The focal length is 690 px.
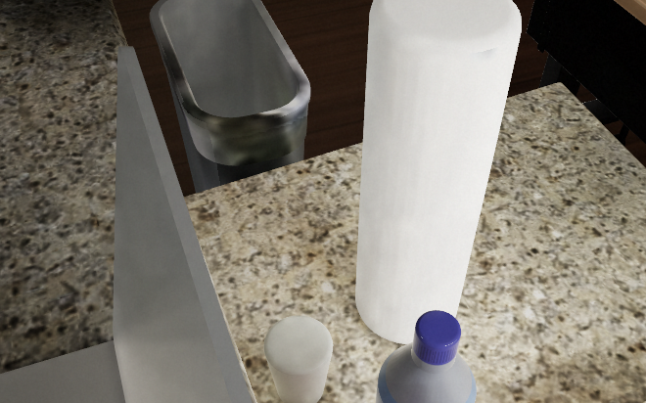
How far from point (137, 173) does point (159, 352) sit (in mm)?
69

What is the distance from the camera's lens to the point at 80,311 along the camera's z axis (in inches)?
17.47

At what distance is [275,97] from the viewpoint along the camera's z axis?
3.480 feet

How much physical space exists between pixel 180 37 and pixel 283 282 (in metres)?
0.638

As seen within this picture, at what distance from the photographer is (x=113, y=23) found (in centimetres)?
68.1

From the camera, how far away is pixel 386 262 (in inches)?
19.47

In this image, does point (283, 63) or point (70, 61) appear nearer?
point (70, 61)

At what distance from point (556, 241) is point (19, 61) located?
1.700ft

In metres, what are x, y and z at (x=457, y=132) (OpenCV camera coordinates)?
(0.077, -0.040, 0.398)

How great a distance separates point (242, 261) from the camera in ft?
2.051

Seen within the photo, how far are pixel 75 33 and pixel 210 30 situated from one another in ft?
1.592

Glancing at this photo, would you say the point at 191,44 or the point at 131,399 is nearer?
the point at 131,399

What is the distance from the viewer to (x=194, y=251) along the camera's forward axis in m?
0.203

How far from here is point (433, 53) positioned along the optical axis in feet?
1.192

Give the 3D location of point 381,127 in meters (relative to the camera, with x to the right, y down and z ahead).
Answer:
(0.035, -0.044, 0.418)

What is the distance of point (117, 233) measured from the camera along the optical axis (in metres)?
0.343

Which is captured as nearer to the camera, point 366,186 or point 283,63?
point 366,186

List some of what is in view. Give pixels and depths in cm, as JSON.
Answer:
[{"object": "white cup", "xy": [309, 360], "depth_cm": 47.8}, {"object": "rubbish bin", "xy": [242, 112], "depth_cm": 125.5}]
